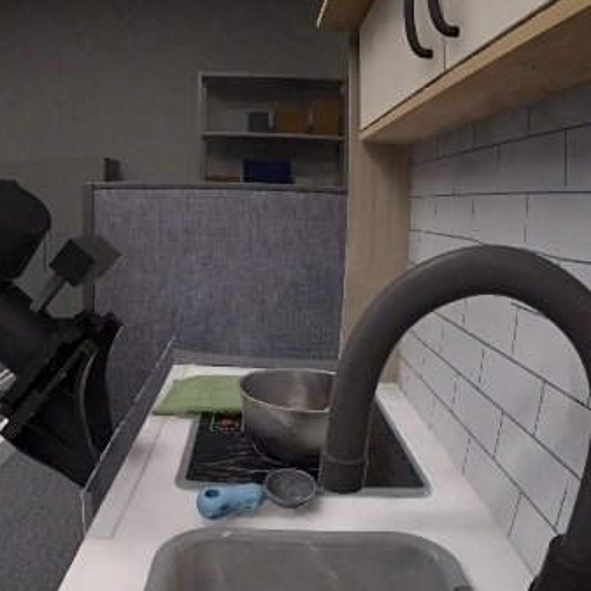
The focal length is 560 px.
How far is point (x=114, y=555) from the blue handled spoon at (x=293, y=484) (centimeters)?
About 14.3 cm, straight-line.
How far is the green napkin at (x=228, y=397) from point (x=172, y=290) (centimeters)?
About 26.8 cm, straight-line.
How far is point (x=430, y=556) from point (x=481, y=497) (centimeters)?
About 9.9 cm, straight-line.
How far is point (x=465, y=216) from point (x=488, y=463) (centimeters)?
About 20.8 cm, straight-line.
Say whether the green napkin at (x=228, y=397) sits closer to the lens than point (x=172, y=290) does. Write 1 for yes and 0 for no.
1
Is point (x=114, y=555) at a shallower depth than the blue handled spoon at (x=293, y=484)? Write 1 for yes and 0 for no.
1
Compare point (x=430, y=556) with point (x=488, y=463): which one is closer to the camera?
Point (x=430, y=556) is closer to the camera.
